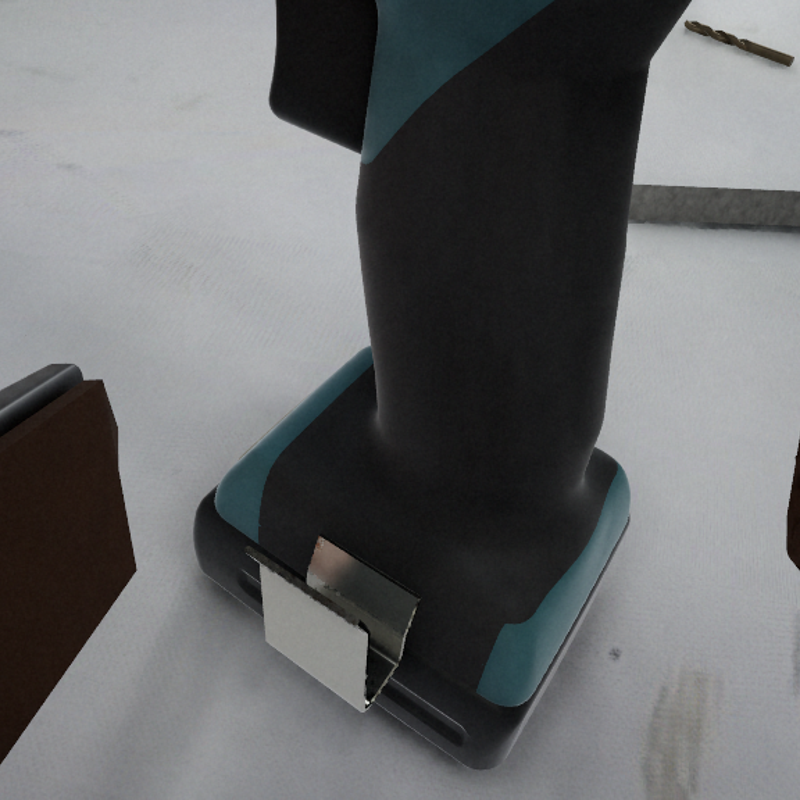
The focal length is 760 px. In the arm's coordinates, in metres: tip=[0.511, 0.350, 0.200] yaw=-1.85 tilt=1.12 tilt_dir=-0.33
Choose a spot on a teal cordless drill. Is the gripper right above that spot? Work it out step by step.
Teal cordless drill: at (478, 421)
Where the gripper would land: (409, 776)
Gap right in the image ≈ 0.007 m
Gap up in the image ≈ 0.028 m
Image right, in the arm's axes = (cos(yaw), sin(yaw)) = (cos(-1.85), sin(-1.85)) = (-0.276, -0.961)
Image up, in the arm's axes = (-sin(yaw), cos(yaw)) = (0.961, -0.276)
Move = gap right · image right + gap up · image up = 0.007 · (-0.276, -0.961) + 0.028 · (0.961, -0.276) = (0.025, -0.014) m
Target = tip + move = (0.511, 0.350) + (0.025, -0.014) = (0.536, 0.336) m
Distance to move = √(0.025² + (-0.014)²) = 0.029 m
Lined up (within 0.02 m)? 0.029 ≥ 0.02, so no
